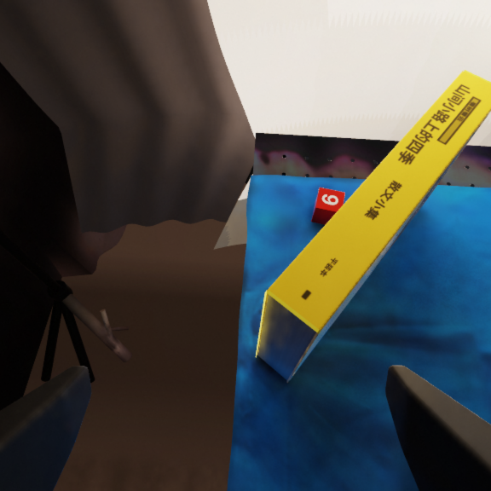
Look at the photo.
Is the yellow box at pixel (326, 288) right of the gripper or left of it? Right.
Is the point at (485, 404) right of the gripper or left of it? Right.
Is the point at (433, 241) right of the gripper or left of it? Right.
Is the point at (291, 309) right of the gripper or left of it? Right.
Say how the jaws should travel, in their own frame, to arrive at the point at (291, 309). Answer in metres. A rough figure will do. 0.03 m right, 0.03 m down, 0.10 m forward.
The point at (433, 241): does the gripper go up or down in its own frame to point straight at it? Down.
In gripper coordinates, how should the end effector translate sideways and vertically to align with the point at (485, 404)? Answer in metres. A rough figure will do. 0.22 m right, 0.18 m down.
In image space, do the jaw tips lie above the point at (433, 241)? No.
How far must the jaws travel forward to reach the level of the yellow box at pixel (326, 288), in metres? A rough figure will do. 0.11 m.
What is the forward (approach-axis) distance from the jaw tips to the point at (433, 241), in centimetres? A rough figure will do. 32 cm forward.
